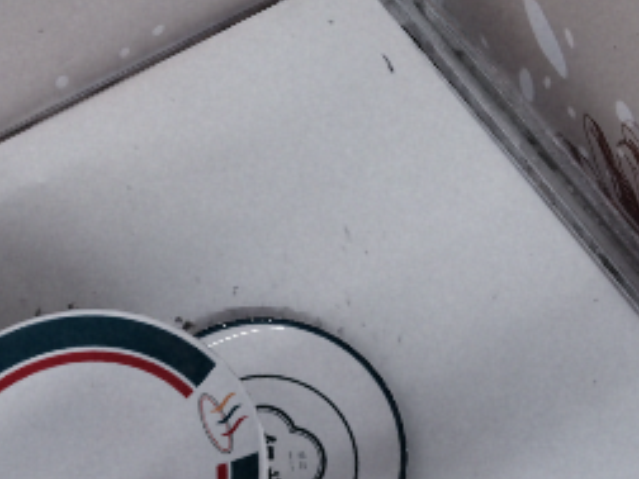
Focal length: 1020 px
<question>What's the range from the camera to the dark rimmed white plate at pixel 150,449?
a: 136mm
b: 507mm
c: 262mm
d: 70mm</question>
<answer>b</answer>
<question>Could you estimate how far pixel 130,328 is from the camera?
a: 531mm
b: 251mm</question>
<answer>a</answer>
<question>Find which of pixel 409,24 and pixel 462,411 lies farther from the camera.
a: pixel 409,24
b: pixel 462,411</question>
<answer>a</answer>
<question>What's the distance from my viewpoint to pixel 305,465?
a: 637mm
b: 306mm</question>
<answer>a</answer>
